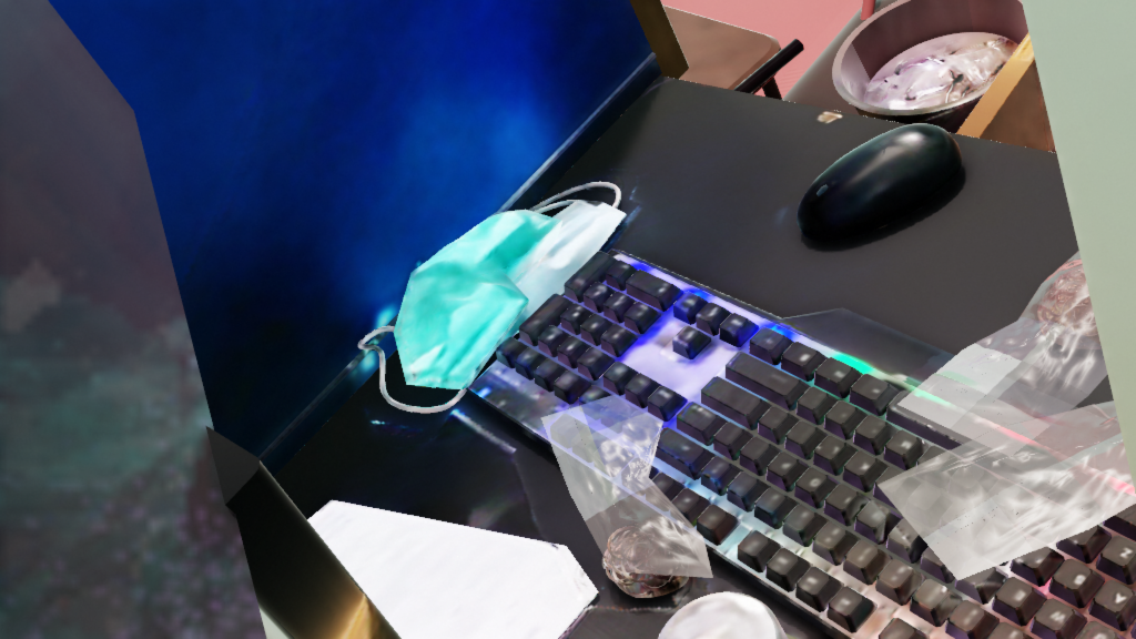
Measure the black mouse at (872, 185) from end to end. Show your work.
Actual span ≈ 10.0 cm
Endpoints: (797, 223), (957, 143)
Span in pixels = √((957 - 797)² + (223 - 143)²) = 179 px
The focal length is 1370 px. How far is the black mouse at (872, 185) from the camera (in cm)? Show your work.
Distance from the camera = focal length · actual span / span in pixels = 1370 · 10.0 / 179 = 76.5 cm
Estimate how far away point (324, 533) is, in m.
0.79
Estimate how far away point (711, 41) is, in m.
1.76
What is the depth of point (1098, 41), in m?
0.21
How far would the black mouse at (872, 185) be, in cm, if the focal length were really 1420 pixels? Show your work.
Distance from the camera = focal length · actual span / span in pixels = 1420 · 10.0 / 179 = 79.3 cm
